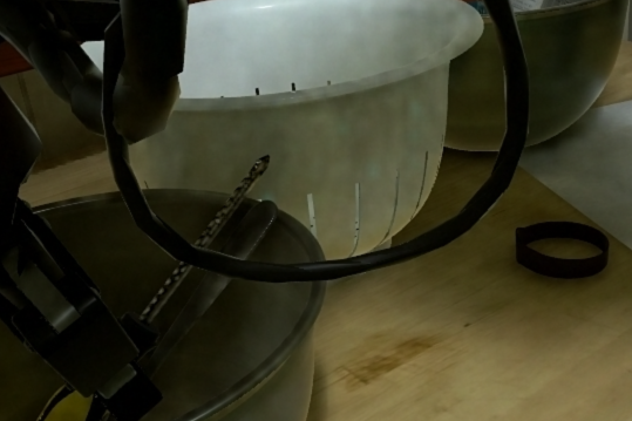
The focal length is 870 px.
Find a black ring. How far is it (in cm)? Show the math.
Pixel: (591, 265)
Edge pixels: (515, 250), (608, 250)
Apparent span = 608 − 515 = 93 px
Real span ≈ 5.9 cm
Depth = focal length × real span ÷ apparent span = 870 × 5.9 ÷ 93 = 55.2 cm
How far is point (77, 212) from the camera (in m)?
0.46
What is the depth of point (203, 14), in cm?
65.4
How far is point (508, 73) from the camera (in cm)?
19.8
